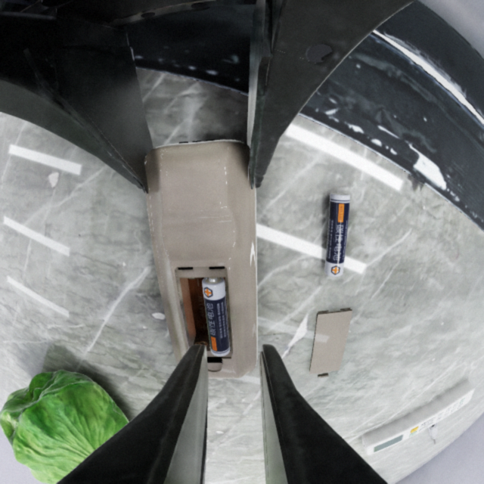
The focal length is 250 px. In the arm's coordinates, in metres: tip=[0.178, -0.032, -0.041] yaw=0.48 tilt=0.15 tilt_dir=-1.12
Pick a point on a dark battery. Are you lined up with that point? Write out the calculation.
Dark battery: at (218, 331)
Where the gripper would land: (237, 321)
Gap right in the picture ≈ -0.009 m
Gap up in the picture ≈ -0.001 m
Picture right, in the arm's axes = (cos(yaw), sin(yaw)) = (cos(0.48), sin(0.48)) = (0.887, 0.462)
Picture up, in the arm's axes = (-sin(yaw), cos(yaw)) = (-0.462, 0.887)
Move = gap right × picture right + gap up × picture up = -0.009 × (0.887, 0.462) + (-0.001) × (-0.462, 0.887) = (-0.008, -0.005) m
Target = tip + move = (0.178, -0.032) + (-0.008, -0.005) = (0.170, -0.037) m
Length of the move = √((-0.008)² + (-0.005)²) = 0.009 m
Lined up (within 0.02 m)? 0.009 < 0.02, so yes
